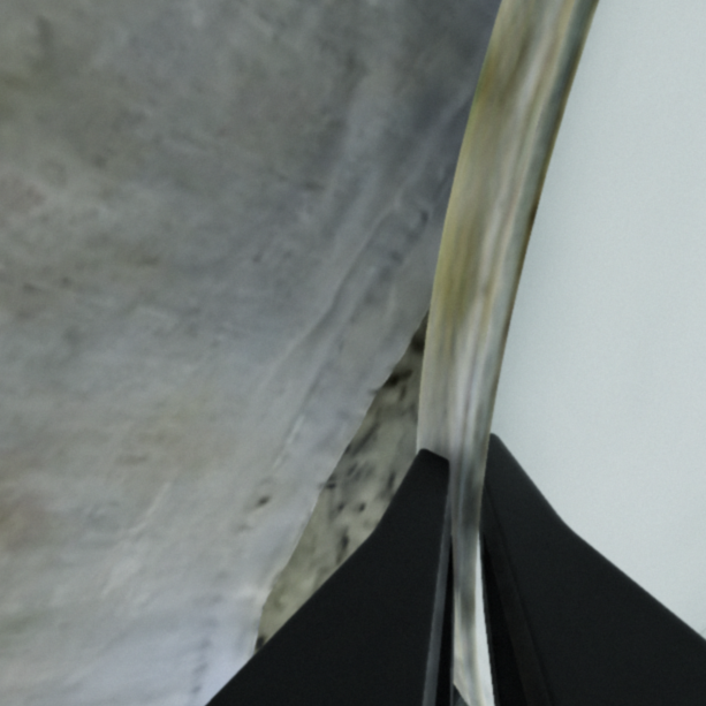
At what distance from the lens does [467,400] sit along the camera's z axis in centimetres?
9.4

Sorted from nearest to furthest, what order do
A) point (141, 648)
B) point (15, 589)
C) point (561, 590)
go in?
point (561, 590), point (15, 589), point (141, 648)

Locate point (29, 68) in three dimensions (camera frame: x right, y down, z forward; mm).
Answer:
(-64, -57, 149)

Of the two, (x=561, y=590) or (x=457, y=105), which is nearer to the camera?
(x=561, y=590)

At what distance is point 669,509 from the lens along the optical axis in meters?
0.190

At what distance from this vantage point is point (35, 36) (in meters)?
0.147

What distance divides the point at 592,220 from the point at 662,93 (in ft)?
0.079

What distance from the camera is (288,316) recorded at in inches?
8.30

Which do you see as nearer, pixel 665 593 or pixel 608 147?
pixel 608 147

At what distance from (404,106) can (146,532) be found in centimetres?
13.9

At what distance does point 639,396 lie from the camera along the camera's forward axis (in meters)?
0.152

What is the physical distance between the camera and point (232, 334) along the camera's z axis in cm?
20.2

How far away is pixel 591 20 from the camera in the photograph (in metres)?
0.070

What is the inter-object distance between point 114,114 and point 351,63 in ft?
0.208

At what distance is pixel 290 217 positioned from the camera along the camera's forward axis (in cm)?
19.8

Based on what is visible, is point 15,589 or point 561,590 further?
point 15,589

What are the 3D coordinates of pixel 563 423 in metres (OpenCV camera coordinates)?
(0.040, 0.013, 0.135)

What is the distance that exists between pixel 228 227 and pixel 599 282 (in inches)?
3.98

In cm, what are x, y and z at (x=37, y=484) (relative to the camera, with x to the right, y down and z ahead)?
(-7.5, 3.1, 18.7)

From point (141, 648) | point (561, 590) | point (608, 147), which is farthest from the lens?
point (141, 648)

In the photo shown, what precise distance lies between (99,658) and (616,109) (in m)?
0.199

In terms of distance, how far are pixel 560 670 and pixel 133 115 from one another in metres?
0.147

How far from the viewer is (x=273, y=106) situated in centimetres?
18.2
